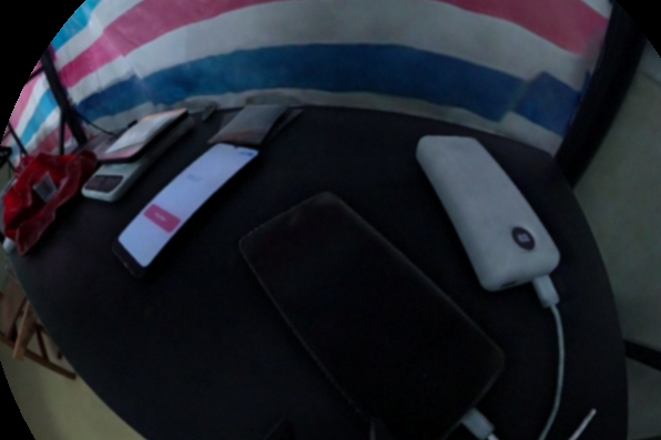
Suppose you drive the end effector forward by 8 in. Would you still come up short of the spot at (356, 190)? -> no
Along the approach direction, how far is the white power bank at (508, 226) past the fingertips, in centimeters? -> That'd be 7.7 cm.
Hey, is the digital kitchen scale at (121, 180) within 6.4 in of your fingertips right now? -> no
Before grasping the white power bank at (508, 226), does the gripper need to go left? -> no
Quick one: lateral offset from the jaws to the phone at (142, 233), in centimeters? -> About 17.3 cm left.
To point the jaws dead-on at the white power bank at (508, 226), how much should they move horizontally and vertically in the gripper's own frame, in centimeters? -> The gripper should go 11.0 cm right and 7.0 cm up.
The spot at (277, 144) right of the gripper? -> no
